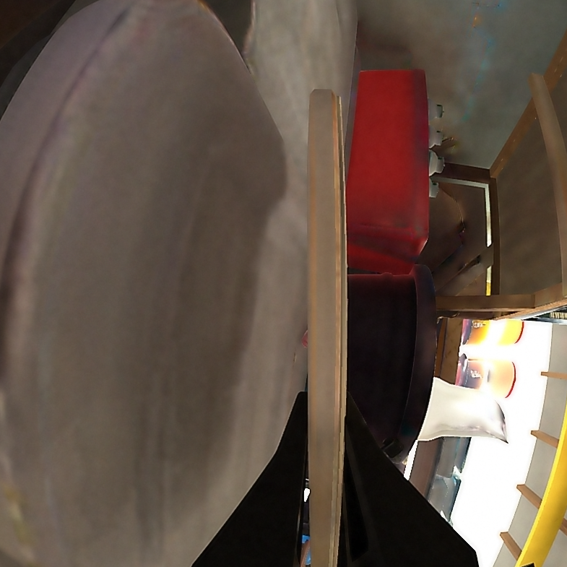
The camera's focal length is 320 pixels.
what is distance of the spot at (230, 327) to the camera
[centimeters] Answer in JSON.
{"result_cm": 16.4}
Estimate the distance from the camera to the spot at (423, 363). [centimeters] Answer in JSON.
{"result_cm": 49.7}
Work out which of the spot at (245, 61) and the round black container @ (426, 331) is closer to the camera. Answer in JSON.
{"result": "spot at (245, 61)"}
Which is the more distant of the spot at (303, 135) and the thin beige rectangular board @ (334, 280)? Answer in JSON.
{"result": "spot at (303, 135)"}
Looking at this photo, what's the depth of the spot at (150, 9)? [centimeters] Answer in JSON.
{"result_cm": 6.7}
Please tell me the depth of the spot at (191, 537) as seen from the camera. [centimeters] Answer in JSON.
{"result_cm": 12.9}
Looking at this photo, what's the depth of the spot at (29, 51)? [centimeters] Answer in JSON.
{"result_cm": 8.2}
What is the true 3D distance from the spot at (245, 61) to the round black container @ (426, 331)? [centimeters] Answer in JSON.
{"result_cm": 51.0}
